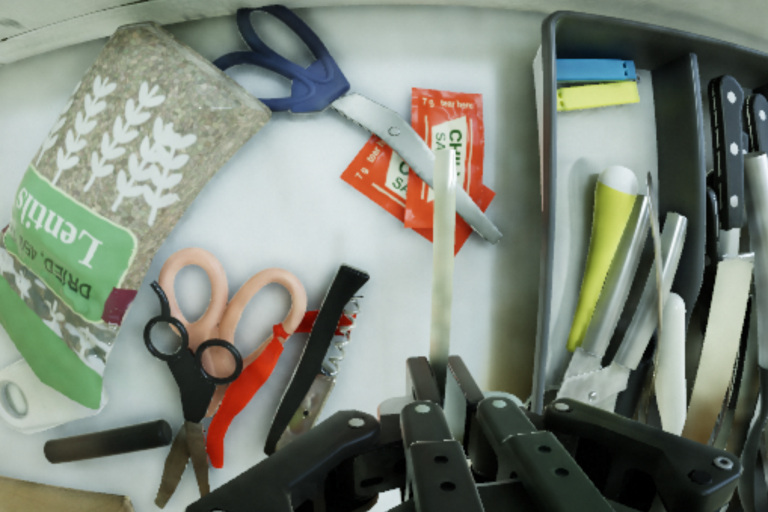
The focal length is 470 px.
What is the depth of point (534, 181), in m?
0.255
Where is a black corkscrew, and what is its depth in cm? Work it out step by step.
Position in the image: (299, 408)
Edges: (301, 356), (339, 372)
Apparent size = √((339 − 301)² + (372 − 356)²) = 41 px
Actual size ≈ 2.3 cm
Depth = focal length × actual size / apparent size = 470 × 2.3 / 41 = 26.4 cm
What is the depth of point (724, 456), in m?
0.081
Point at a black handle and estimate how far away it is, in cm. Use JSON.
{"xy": [79, 447], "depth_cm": 25.7}
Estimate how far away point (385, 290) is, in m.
0.263
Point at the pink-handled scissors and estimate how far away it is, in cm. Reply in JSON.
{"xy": [215, 313], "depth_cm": 25.3}
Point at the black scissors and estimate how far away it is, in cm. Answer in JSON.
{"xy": [201, 384], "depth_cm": 25.5}
